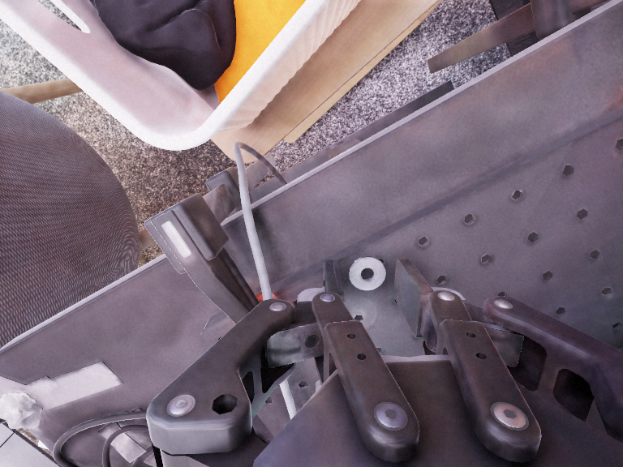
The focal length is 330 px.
range to the metal washer at x=380, y=269 (inches): 6.9
the clamp at x=186, y=226 depth value (inches): 5.4
the point at x=50, y=174 depth value (inches): 16.6
range to the point at x=470, y=109 (inches): 6.5
camera proximity the point at x=248, y=435 vs the point at x=99, y=307: point at x=248, y=435
measured distance the clamp at x=186, y=226 to the metal washer at x=380, y=269 (inches): 3.9
depth reading for the point at x=500, y=375 (inches): 3.1
